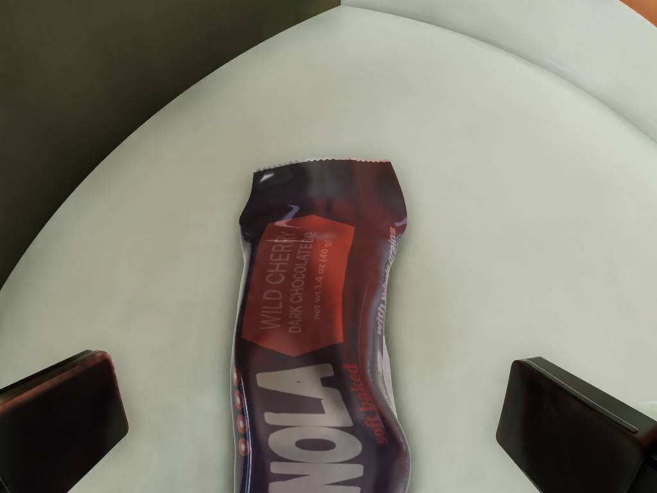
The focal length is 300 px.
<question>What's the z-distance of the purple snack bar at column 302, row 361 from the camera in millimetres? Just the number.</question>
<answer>69</answer>
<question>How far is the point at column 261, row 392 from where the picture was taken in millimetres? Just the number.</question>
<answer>64</answer>
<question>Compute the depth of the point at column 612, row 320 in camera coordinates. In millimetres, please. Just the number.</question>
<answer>87</answer>
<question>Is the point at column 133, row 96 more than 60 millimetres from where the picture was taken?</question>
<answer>Yes.</answer>
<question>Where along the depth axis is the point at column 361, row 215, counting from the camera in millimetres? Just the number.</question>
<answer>93</answer>
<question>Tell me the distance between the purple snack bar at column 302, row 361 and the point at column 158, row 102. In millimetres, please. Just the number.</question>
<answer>168</answer>
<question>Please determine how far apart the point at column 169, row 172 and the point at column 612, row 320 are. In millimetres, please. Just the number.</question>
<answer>208</answer>
